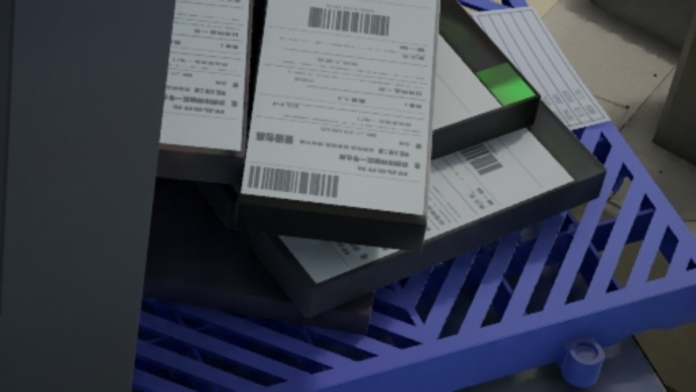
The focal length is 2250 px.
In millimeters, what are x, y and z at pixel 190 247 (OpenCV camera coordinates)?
(-70, 23, 999)

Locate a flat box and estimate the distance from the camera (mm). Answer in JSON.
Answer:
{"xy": [373, 183], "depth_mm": 951}

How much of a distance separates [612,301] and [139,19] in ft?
1.365

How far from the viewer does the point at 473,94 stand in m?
1.035

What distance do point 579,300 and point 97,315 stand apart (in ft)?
1.216

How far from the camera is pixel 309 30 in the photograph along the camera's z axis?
1.013 m

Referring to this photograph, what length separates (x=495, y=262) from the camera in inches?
40.75

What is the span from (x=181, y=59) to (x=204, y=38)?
0.057 ft

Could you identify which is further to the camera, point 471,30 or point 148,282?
point 471,30

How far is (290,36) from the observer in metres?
1.009

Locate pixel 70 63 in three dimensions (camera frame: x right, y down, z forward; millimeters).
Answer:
(-83, -39, 668)

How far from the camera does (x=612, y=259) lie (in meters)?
1.046

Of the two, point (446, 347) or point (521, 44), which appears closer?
point (446, 347)

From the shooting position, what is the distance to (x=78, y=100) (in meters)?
0.681

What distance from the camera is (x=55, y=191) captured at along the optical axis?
0.706 m

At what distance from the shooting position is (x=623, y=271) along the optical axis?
234.5 cm

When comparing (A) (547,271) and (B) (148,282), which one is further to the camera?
(A) (547,271)

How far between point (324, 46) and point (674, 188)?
1.385 m
